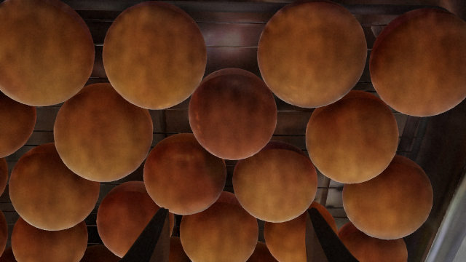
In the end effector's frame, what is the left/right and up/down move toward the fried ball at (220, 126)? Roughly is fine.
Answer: 1 centimeter left, 2 centimeters up
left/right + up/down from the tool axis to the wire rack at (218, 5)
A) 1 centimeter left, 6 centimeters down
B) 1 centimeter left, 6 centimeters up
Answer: B)
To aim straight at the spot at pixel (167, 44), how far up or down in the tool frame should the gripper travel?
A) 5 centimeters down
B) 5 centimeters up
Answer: B)
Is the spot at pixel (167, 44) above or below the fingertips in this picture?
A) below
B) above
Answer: B)
